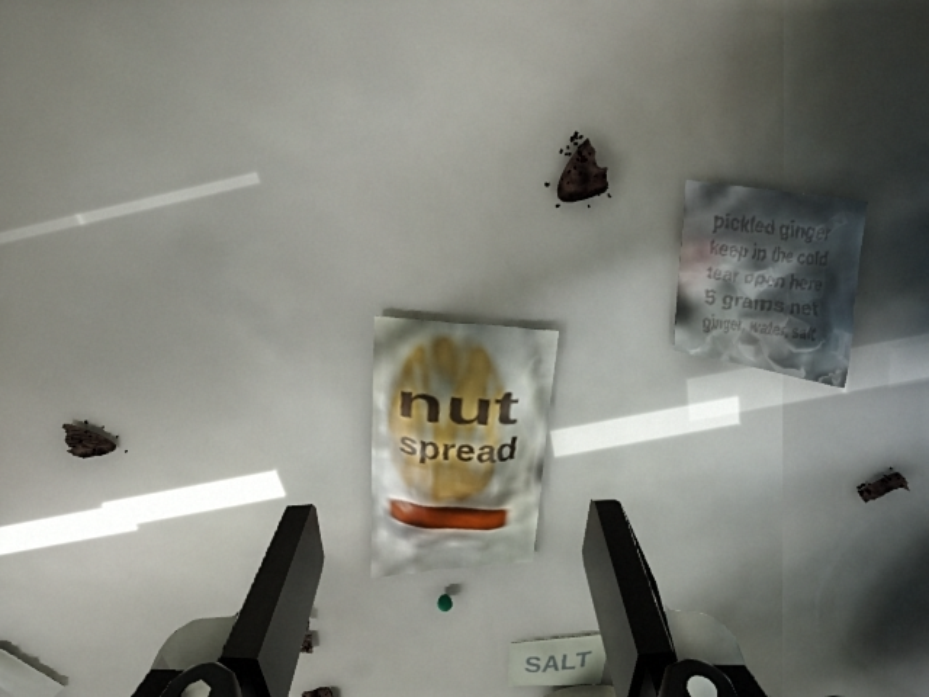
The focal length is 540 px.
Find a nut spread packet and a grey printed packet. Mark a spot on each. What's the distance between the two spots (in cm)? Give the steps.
Nut spread packet: pixel (486, 456), depth ≈ 15.6 cm
Grey printed packet: pixel (778, 280), depth ≈ 14.2 cm
Difference in the image plane ≈ 9.1 cm
Depth difference = 15.6 - 14.2 = 1.4 cm
Straight-line distance = √(difference in the image plane² + depth difference²) = √(9.1² + 1.4²) = 9.2 cm
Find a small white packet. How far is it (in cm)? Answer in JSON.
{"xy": [556, 661], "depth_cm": 19.5}
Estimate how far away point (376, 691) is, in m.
0.20
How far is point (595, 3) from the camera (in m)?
0.12
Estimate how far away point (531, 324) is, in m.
0.15
